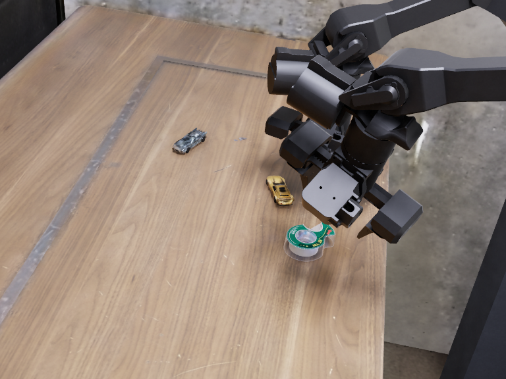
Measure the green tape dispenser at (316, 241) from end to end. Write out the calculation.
Real size ≈ 7.8 cm
Edge pixels: (284, 245), (335, 239)
Size in the image = sqrt((335 - 284)^2 + (245 - 239)^2) = 51 px
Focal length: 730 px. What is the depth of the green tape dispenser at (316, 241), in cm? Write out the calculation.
Depth = focal length * real size / size in the image = 730 * 7.8 / 51 = 111.6 cm
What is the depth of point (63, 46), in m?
1.533
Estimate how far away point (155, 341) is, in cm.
87.9
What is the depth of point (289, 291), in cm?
98.0
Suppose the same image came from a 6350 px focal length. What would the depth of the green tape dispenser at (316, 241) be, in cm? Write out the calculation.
Depth = focal length * real size / size in the image = 6350 * 7.8 / 51 = 971.2 cm
